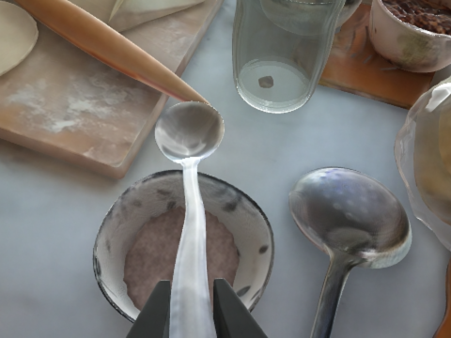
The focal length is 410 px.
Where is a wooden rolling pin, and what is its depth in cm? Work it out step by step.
Position in the image: (134, 64)
Edge pixels: (105, 63), (123, 36)
Size in pixels = √((123 − 105)² + (63 − 36)²) = 32 px
Actual size ≈ 2.9 cm
Depth = focal length × actual size ÷ size in pixels = 410 × 2.9 ÷ 32 = 37.2 cm
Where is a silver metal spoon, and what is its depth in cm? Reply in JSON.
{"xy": [192, 310], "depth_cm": 9.9}
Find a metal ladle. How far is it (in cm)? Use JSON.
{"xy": [382, 226], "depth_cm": 29.5}
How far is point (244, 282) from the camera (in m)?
0.289
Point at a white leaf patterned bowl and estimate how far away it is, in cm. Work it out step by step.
Position in the image: (158, 187)
Edge pixels: (106, 299), (162, 171)
Size in pixels = √((162 − 106)² + (299 − 171)²) = 140 px
Actual size ≈ 9.4 cm
Depth = focal length × actual size ÷ size in pixels = 410 × 9.4 ÷ 140 = 27.5 cm
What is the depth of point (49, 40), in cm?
40.9
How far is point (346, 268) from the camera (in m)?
0.284
